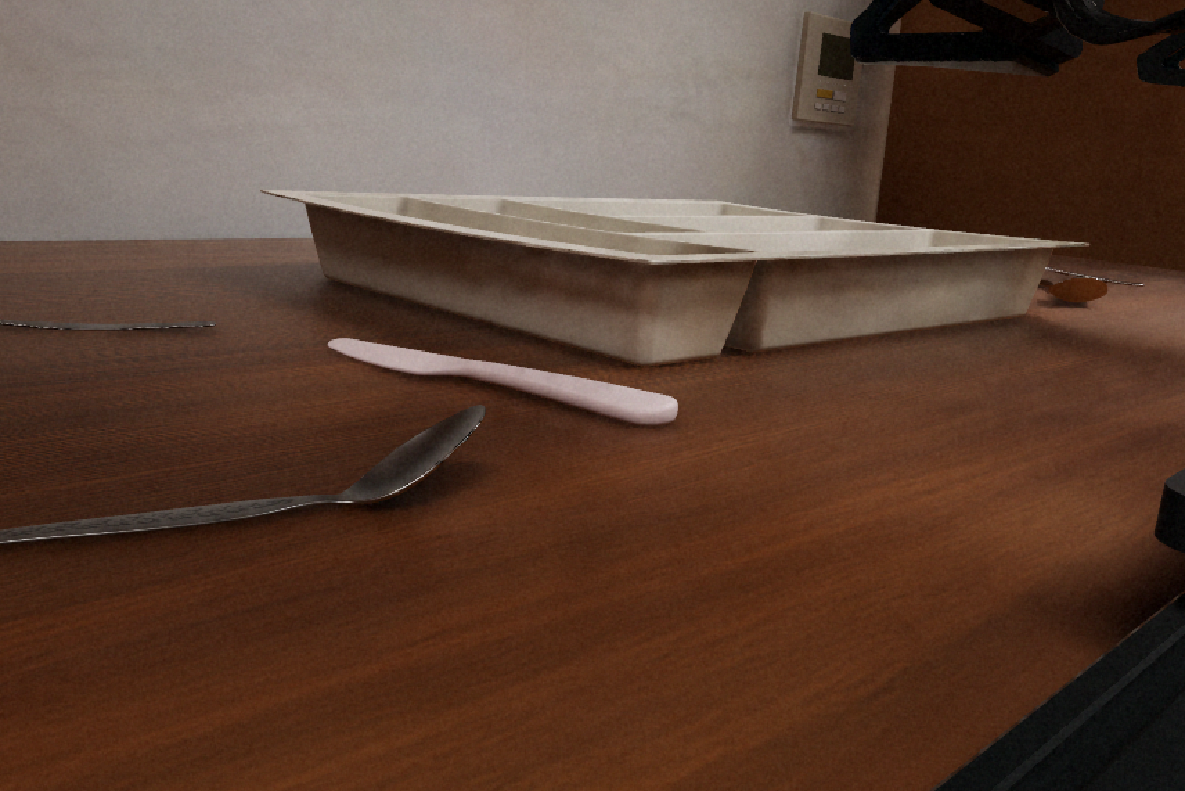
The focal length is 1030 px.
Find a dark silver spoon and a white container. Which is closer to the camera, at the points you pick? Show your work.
Dark silver spoon: pixel (436, 438), depth ≈ 28.4 cm
White container: pixel (663, 297), depth ≈ 44.0 cm
Depths: 28.4 < 44.0
Closer to the camera: dark silver spoon
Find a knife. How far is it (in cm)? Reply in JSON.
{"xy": [594, 401], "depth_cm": 37.1}
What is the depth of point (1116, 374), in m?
0.531
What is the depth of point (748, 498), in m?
0.297
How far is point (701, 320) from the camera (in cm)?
46.5
